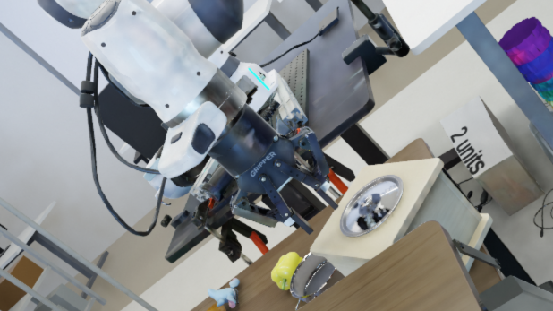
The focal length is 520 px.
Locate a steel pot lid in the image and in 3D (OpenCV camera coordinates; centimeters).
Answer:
(369,201), at (11.3, 5.6, 63.6)

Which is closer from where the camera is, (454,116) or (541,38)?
(541,38)

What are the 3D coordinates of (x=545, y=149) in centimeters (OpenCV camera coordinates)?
(84.5, -2.0, 163.7)

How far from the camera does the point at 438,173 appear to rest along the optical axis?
0.607 m

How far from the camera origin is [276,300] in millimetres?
880

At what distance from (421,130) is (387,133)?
25.1 cm

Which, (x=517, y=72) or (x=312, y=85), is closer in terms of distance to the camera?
(x=312, y=85)

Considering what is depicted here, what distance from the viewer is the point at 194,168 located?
1.328 metres

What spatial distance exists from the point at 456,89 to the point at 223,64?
1.469 meters

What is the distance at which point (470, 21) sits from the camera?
1373 millimetres

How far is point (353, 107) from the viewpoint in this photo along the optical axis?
39.94 inches

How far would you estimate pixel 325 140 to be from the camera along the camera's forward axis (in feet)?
3.357

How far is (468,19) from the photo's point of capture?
1.370 m

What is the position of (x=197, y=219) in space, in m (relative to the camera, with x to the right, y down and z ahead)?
(-0.168, 0.135, 1.108)

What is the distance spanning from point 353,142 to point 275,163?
141.7 centimetres

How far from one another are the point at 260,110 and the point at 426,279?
41.06 inches

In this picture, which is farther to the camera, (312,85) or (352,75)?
(312,85)

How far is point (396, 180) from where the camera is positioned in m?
0.640
